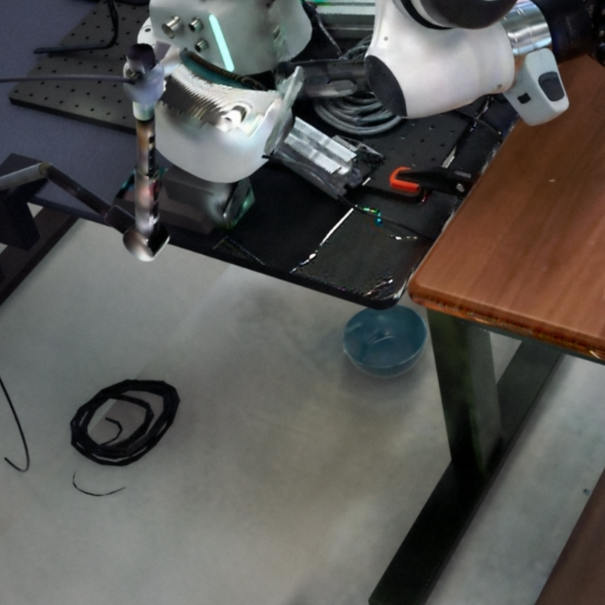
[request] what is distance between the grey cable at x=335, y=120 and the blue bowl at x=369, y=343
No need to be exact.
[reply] Estimated: 81 cm.
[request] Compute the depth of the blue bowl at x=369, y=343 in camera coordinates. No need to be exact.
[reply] Around 237 cm.
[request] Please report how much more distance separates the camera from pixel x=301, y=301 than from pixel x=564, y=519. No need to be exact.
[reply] 41 cm farther.
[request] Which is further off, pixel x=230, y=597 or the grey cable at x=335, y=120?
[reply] It's pixel x=230, y=597.
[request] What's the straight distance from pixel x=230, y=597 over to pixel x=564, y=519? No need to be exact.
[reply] I get 52 cm.
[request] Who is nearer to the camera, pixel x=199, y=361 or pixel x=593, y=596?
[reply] That would be pixel x=593, y=596.
